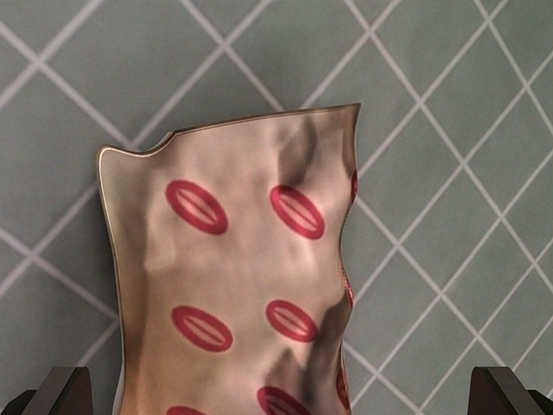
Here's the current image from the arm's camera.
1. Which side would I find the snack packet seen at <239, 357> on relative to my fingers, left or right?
The snack packet seen at <239, 357> lies to the gripper's left.
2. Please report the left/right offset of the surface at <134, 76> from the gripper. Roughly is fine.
The off-center distance of the surface at <134, 76> from the gripper centerline is 5 centimeters left.
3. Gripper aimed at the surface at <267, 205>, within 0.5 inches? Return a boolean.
false
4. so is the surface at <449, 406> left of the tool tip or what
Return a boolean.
false
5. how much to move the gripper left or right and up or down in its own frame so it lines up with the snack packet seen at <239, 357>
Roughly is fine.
In the tool frame, pointing the fingers straight at the snack packet seen at <239, 357> calls for a shift of 1 centimeter left and 2 centimeters down.
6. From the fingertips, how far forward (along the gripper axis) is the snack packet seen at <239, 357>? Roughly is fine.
Only counting the approach direction, the snack packet seen at <239, 357> is forward of the fingertip plane by 5 centimeters.
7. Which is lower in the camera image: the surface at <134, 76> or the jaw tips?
The jaw tips are lower in the camera image.
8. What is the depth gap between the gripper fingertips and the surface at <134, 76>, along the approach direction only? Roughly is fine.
The along-axis distance from the fingertips to the surface at <134, 76> works out to 8 centimeters.
